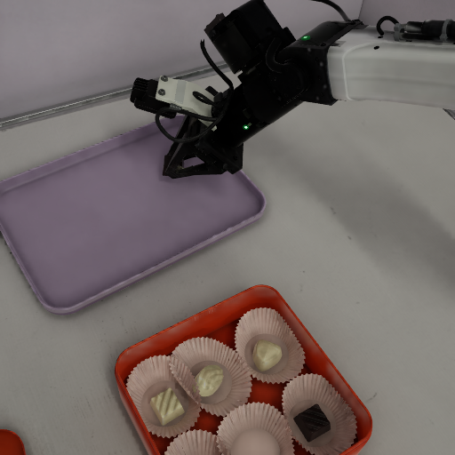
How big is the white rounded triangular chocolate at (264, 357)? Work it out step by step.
Actual size ≈ 3.2 cm
Edge pixels: (258, 370), (272, 343)
Apparent size = √((272 − 258)² + (370 − 343)²) = 30 px
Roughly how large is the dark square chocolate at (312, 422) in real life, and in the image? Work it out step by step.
Actual size ≈ 2.8 cm
Edge pixels: (304, 410), (320, 435)
Apparent size = √((320 − 304)² + (435 − 410)²) = 30 px
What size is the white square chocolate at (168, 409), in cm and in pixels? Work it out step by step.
Actual size ≈ 2.9 cm
Edge pixels: (159, 393), (174, 419)
Apparent size = √((174 − 159)² + (419 − 393)²) = 30 px
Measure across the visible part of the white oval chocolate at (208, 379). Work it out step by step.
Actual size ≈ 2.4 cm
Edge pixels: (200, 371), (217, 388)
Apparent size = √((217 − 200)² + (388 − 371)²) = 24 px
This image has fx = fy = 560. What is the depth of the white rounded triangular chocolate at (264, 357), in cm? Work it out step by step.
Depth = focal length × actual size / apparent size = 560 × 3.2 / 30 = 59.7 cm
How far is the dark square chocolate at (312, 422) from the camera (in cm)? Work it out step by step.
Depth = focal length × actual size / apparent size = 560 × 2.8 / 30 = 52.3 cm
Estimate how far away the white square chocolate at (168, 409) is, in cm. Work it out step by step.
Depth = focal length × actual size / apparent size = 560 × 2.9 / 30 = 54.1 cm
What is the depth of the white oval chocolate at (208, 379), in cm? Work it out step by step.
Depth = focal length × actual size / apparent size = 560 × 2.4 / 24 = 56.0 cm
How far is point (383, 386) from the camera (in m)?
0.58
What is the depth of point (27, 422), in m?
0.54
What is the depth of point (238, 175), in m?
0.76
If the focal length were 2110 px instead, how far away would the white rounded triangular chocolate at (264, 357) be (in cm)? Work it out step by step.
Depth = focal length × actual size / apparent size = 2110 × 3.2 / 30 = 225.1 cm
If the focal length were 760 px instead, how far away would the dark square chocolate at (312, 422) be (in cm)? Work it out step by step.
Depth = focal length × actual size / apparent size = 760 × 2.8 / 30 = 70.9 cm
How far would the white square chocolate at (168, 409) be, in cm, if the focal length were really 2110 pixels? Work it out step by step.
Depth = focal length × actual size / apparent size = 2110 × 2.9 / 30 = 204.0 cm
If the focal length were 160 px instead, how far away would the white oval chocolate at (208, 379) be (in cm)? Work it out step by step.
Depth = focal length × actual size / apparent size = 160 × 2.4 / 24 = 16.0 cm
